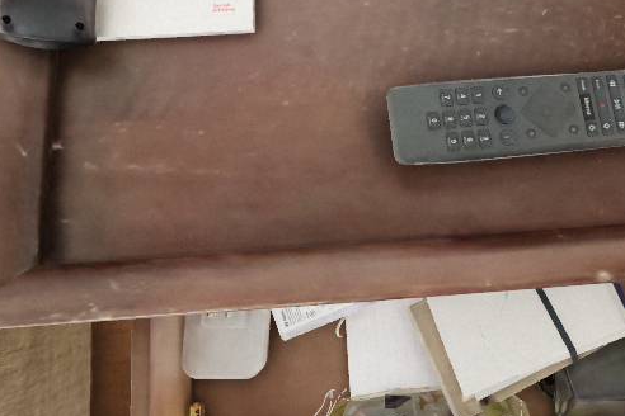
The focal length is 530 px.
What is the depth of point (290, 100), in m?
0.330
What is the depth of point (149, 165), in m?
0.320
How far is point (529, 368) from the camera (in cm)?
35.7
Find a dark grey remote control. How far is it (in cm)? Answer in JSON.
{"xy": [513, 105], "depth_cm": 30.7}
